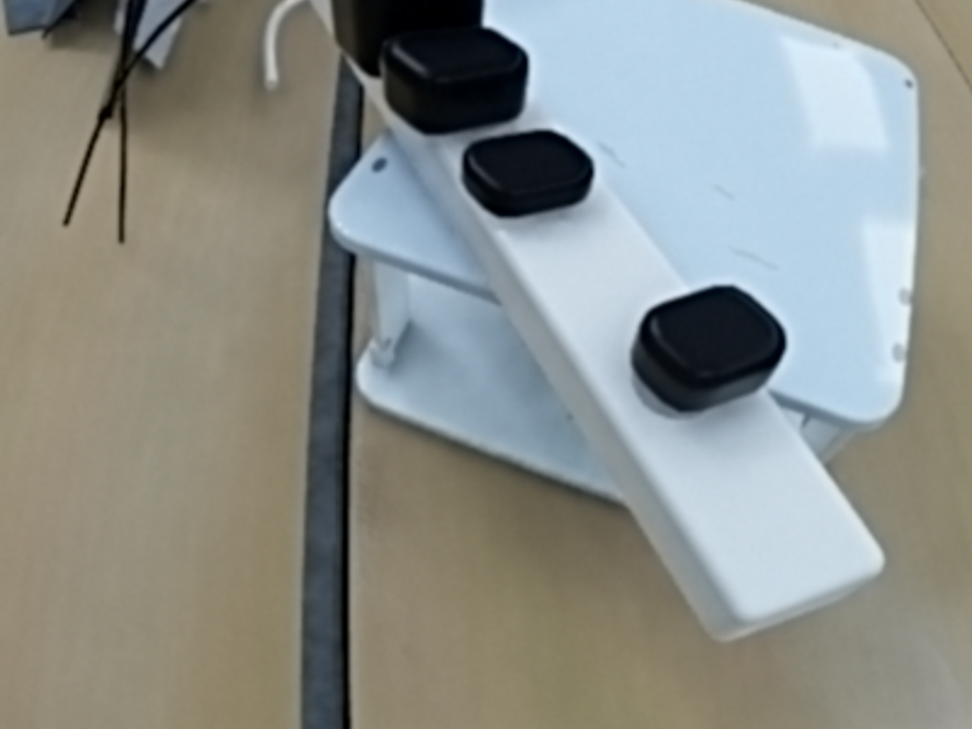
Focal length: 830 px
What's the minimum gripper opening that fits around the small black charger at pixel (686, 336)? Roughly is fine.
~5 cm.
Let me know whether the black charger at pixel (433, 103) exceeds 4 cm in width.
Yes.
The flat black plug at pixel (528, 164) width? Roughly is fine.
~3 cm.
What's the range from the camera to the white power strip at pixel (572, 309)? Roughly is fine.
~27 cm.
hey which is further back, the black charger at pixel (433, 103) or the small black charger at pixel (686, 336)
The black charger.
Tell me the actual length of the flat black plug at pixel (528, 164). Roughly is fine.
~5 cm.
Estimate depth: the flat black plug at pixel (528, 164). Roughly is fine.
~29 cm.
